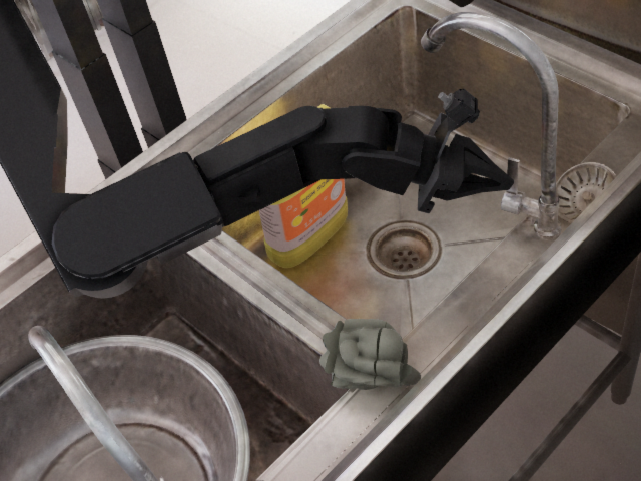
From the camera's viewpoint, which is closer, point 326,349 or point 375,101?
point 326,349

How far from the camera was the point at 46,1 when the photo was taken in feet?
4.09

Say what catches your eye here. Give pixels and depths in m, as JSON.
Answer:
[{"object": "grey green cloth", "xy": [356, 363], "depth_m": 0.966}, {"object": "silver tap spout", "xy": [547, 149], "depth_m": 1.002}]

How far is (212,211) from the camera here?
0.95 m

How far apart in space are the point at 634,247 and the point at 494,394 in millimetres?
265

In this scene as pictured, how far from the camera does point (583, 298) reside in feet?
3.33

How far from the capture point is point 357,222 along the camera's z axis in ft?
4.74

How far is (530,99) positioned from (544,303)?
1.707 feet

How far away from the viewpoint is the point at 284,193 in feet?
3.36

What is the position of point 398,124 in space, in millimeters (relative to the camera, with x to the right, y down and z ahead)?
(86, -127, 1010)

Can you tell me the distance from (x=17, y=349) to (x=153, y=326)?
22.2 cm

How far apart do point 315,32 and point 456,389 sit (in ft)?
2.35

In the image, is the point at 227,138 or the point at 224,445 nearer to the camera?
the point at 224,445

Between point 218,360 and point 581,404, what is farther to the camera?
point 581,404

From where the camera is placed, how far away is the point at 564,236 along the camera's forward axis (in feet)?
3.14

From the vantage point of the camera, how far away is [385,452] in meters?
0.81

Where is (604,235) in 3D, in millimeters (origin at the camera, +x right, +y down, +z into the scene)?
(299, -5, 964)

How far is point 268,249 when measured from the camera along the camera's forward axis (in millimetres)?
1375
